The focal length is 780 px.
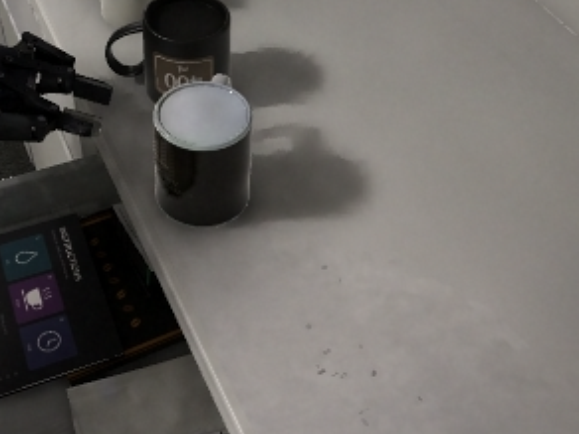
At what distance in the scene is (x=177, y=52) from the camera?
2.432 feet

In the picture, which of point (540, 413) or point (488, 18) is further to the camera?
point (488, 18)

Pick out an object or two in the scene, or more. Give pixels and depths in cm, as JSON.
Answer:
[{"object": "leaflet", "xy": [149, 333], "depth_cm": 85.0}, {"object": "black manual", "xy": [24, 329], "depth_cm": 83.4}, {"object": "white mug", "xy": [125, 6], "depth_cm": 85.8}, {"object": "dark brown mug", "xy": [209, 173], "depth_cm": 65.2}]

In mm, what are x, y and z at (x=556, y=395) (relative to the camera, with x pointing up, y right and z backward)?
(-141, 211, -626)

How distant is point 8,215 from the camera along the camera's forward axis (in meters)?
0.91

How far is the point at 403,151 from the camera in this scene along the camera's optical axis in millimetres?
792

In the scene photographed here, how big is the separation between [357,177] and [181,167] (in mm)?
194

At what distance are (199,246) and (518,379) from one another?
11.40 inches

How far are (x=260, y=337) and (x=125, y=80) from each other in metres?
0.35

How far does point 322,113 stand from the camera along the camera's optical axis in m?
0.82

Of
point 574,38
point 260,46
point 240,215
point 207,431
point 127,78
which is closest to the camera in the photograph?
point 240,215

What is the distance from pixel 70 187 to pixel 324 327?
0.42 m

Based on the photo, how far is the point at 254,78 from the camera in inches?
33.35

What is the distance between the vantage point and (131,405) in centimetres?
77.8

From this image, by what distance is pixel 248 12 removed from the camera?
36.38 inches

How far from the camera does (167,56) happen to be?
0.75m

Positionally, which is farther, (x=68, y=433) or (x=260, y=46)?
(x=260, y=46)

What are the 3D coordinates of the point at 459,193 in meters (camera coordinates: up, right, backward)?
(0.023, 0.164, -0.761)
